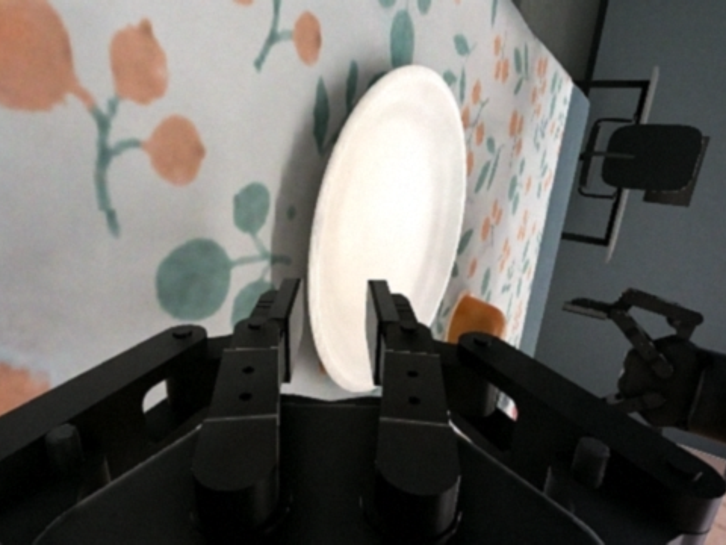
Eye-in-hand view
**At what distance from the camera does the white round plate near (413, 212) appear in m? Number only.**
0.319

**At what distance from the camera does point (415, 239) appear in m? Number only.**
0.332

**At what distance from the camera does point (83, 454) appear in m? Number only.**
0.080

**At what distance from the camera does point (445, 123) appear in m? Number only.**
0.309

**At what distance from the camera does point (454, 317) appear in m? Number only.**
0.468

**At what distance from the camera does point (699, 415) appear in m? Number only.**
0.367

